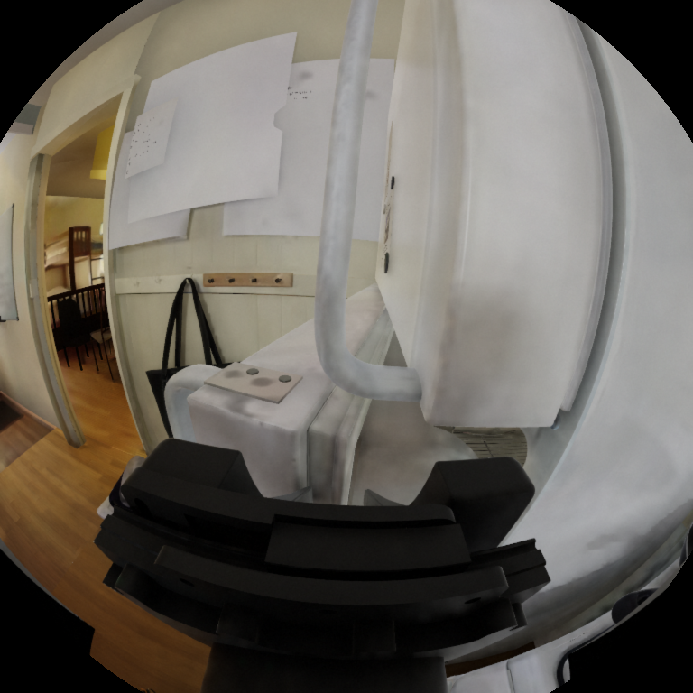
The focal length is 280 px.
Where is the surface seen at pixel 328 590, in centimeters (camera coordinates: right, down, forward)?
(-0.2, 3.0, 2.4)

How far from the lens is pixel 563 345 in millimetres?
92

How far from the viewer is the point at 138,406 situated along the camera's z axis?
41.50 inches

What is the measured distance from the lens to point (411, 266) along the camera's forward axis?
0.179 metres

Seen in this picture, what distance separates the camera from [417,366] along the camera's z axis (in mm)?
136

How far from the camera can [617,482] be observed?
0.387 ft

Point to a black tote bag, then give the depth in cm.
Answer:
[161,379], 89.4 cm

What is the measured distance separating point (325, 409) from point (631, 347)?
6.74 inches

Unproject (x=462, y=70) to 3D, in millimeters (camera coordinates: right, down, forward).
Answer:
(45, -106, 61)

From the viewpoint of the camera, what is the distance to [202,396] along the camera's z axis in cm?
13.6

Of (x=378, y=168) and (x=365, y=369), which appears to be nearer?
(x=365, y=369)

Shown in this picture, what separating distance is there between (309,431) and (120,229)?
1.204 metres

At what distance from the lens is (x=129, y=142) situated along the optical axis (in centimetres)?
65.4

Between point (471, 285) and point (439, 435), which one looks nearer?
point (471, 285)

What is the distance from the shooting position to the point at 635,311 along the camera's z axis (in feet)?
0.270

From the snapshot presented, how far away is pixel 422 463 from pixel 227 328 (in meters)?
0.877

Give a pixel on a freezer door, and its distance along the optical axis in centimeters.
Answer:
(475, 331), 9.4 centimeters

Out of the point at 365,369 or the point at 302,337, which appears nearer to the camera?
the point at 365,369

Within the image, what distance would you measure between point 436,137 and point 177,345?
3.420ft
